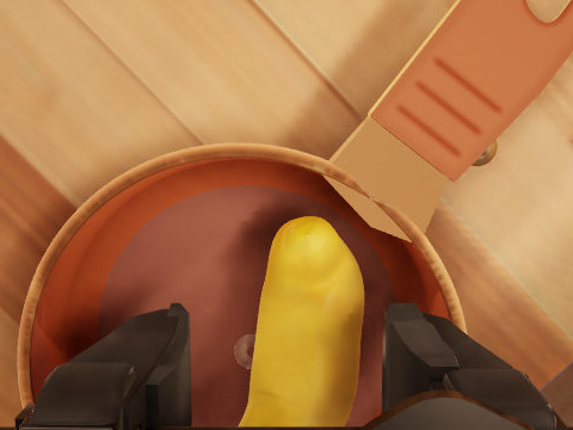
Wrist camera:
[INFO] the yellow banana at (299, 372) depth value: 5.9 in
[INFO] lens-to-surface at (204, 271) distance: 6.7 in
[INFO] the surface at (32, 155) camera depth: 6.6 in
[INFO] distance between the yellow banana at (299, 372) and the surface at (32, 155): 3.0 in
[INFO] distance from camera to the surface at (173, 42): 6.5 in
[INFO] dist the surface at (208, 350) to the surface at (173, 42): 2.7 in
[INFO] the surface at (184, 34) depth estimate: 6.5 in
